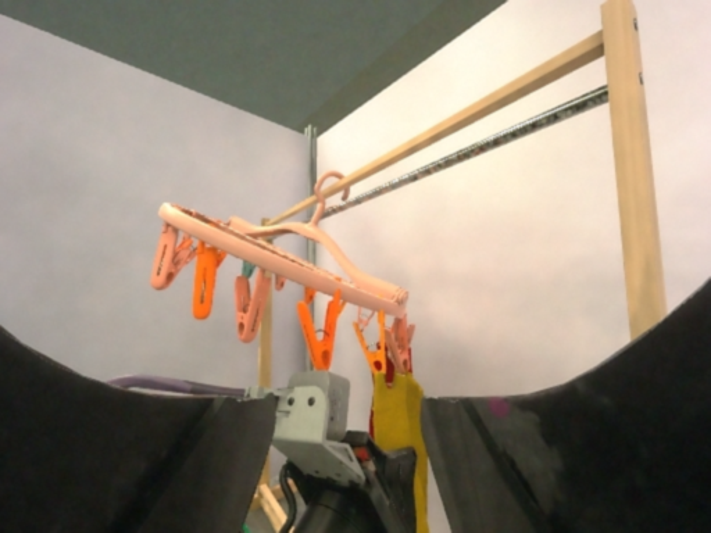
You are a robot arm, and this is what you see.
<question>Note to self: check how much farther the pink hanger located at [196, 226] is from the camera than the spot at pixel [649, 247].</question>
<answer>Around 4.0 inches.</answer>
<question>Do you think the wooden rack located at [628, 133] or the spot at pixel [400, 450] is closer to the camera?</question>
<answer>The wooden rack located at [628, 133].</answer>
<question>Estimate the real-world distance between the pink hanger located at [196, 226] and the yellow sock located at [388, 403].</question>
<answer>Around 9.5 inches.</answer>
<question>Depth to the yellow sock located at [388, 403], please.</question>
<answer>Around 10.9 inches.</answer>
<question>Guess how far the spot at pixel [254, 436] is from the lens.</question>
<answer>Around 3.2 inches.</answer>
<question>In this picture, how far from the camera is the spot at pixel [456, 115]?</question>
<answer>Around 9.6 inches.</answer>
<question>What's the depth to the spot at pixel [254, 414]?</question>
<answer>Around 3.2 inches.</answer>
